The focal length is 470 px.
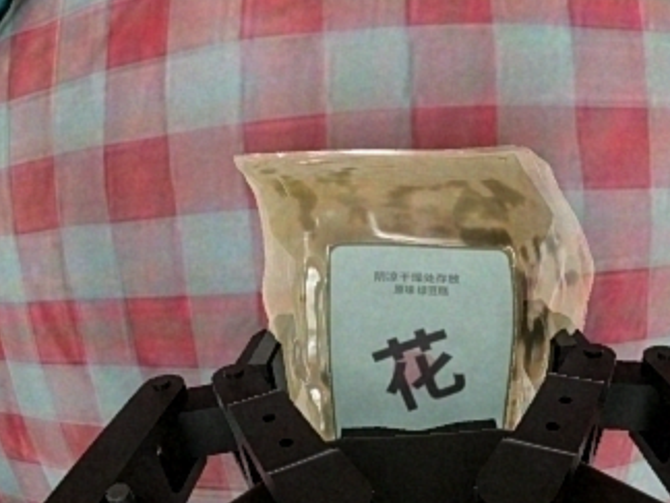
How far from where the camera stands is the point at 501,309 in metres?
0.109

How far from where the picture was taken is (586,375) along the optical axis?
0.091m

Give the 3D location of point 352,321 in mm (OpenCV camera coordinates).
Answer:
(4, 17, 115)

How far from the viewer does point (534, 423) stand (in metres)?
0.072

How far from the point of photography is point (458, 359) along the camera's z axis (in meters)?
0.113

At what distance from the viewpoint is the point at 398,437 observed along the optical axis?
84mm

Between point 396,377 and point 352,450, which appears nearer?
point 352,450

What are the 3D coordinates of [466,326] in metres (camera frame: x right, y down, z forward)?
(0.032, 0.018, 0.111)

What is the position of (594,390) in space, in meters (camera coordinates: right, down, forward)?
(0.049, 0.027, 0.078)

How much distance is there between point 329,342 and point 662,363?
0.270 ft

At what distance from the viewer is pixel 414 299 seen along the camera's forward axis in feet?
0.367

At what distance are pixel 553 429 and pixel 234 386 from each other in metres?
0.071

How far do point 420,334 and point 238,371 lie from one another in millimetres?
46

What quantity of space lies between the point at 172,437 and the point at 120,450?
24 mm

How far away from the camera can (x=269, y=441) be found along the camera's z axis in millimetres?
77

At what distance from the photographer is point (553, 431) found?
2.71 inches

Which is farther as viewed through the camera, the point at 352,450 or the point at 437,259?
the point at 437,259

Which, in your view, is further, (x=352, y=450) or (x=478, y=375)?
(x=478, y=375)

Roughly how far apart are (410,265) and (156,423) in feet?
0.226

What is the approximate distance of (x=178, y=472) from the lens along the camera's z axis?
0.343 ft
